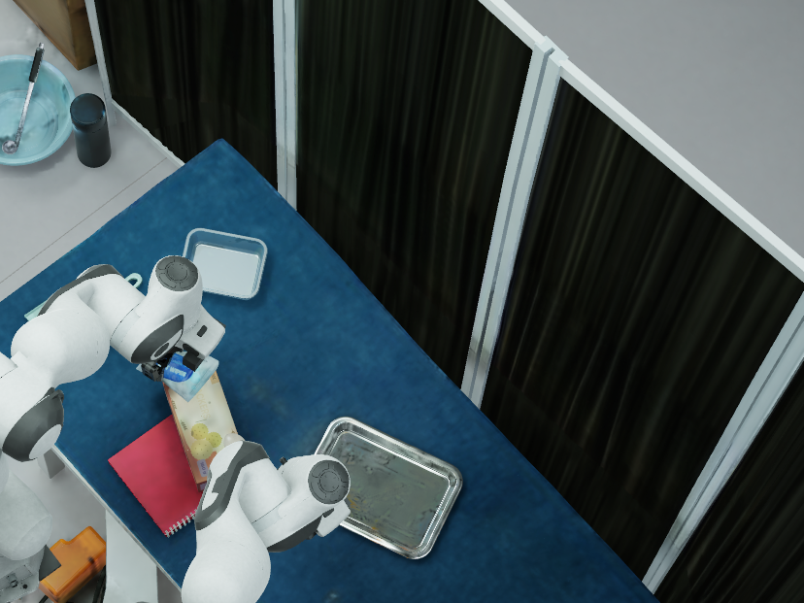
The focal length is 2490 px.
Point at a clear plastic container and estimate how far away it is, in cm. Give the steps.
Location: (241, 263)
Opposite edges: (216, 294), (229, 233)
Size in the image = sqrt((229 - 216)^2 + (294 - 233)^2) = 62 px
True size ≈ 11.6 cm
Depth = focal length * true size / size in the image = 2490 * 11.6 / 62 = 465.9 cm
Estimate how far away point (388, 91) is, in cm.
399.0
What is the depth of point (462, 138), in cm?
388.7
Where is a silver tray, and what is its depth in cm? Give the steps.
Location: (385, 482)
Opposite edges: (358, 533), (402, 441)
Size in the image = sqrt((402 - 358)^2 + (533 - 441)^2) = 102 px
True size ≈ 18.3 cm
Depth = focal length * true size / size in the image = 2490 * 18.3 / 102 = 446.7 cm
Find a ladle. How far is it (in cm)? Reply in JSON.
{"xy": [7, 146], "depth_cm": 528.3}
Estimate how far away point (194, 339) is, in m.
4.06
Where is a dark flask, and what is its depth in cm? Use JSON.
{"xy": [90, 153], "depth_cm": 520.8}
